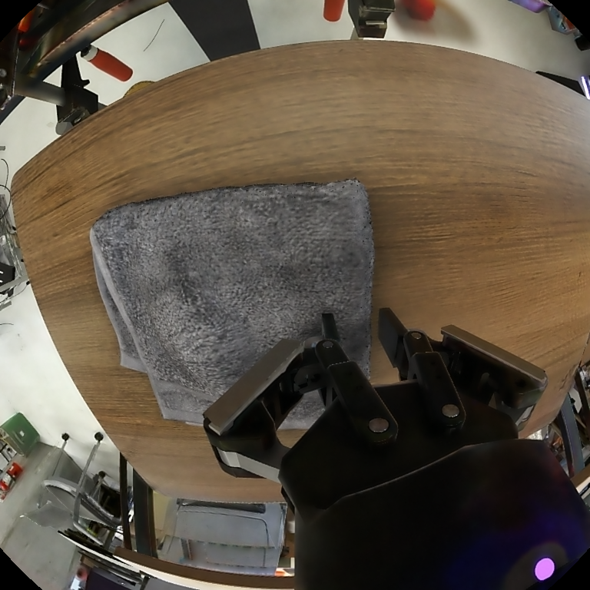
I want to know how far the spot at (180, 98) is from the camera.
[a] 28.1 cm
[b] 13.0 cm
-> b
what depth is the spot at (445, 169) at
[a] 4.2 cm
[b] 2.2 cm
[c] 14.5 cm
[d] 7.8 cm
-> c
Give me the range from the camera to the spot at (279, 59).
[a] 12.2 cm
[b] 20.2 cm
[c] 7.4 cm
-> a
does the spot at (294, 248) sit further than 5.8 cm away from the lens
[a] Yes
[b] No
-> a
